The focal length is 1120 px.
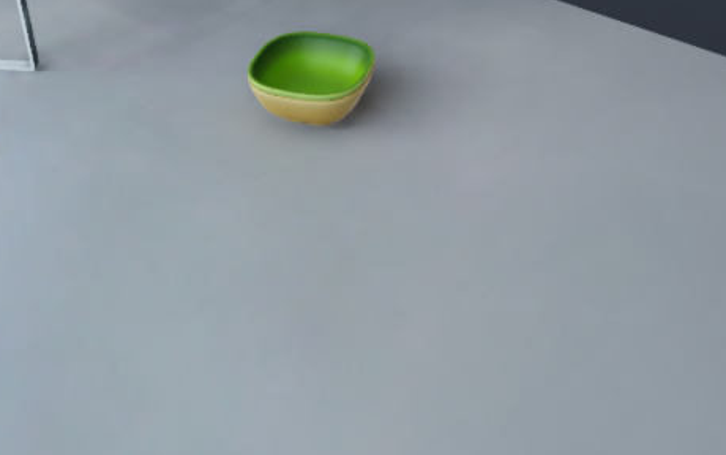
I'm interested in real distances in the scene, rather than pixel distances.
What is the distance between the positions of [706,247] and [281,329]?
0.967 feet

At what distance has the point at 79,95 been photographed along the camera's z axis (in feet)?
3.041

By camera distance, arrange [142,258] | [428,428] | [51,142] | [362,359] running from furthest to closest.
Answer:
[51,142] > [142,258] > [362,359] > [428,428]

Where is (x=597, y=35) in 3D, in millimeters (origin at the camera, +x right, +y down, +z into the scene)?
(208, -170, 994)

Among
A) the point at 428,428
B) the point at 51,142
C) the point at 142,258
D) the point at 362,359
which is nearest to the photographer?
the point at 428,428

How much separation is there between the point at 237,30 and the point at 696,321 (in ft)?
1.647

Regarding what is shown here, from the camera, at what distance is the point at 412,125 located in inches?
34.86

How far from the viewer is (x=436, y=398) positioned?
0.659 metres

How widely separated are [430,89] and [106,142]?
268mm

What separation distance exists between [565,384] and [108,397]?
0.272 meters

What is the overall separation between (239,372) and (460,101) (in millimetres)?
339

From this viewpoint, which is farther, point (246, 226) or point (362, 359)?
point (246, 226)

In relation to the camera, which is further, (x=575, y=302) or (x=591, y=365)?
(x=575, y=302)

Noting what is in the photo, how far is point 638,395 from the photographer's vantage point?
660mm

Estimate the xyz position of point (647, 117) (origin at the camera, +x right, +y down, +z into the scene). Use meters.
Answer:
(0.225, -0.087, 0.890)

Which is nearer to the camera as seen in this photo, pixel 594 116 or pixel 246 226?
pixel 246 226

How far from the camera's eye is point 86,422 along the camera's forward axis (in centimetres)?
64.7

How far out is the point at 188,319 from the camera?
0.714 meters

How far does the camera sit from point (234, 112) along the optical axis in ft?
2.963

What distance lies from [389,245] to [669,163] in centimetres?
23.1

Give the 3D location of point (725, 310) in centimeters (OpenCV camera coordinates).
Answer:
(23.0, 5.2, 71.6)

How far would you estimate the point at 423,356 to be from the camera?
68.7cm

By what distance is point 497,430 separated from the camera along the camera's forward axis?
0.640m
